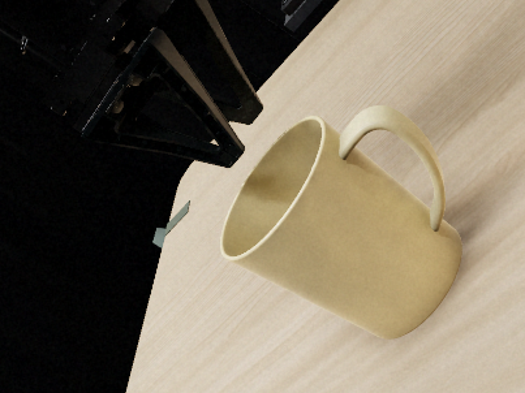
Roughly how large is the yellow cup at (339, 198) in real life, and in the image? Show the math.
Actual size ≈ 12.2 cm
Endpoints: (259, 158), (461, 261)
Apparent size = √((461 − 259)² + (261 − 158)²) = 227 px
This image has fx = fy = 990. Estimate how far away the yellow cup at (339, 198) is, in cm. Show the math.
Depth = focal length × actual size / apparent size = 990 × 12.2 / 227 = 53.2 cm
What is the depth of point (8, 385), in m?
2.046
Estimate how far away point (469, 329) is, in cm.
47.4
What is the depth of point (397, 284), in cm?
49.8
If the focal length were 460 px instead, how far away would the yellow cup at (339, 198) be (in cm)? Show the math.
Depth = focal length × actual size / apparent size = 460 × 12.2 / 227 = 24.7 cm
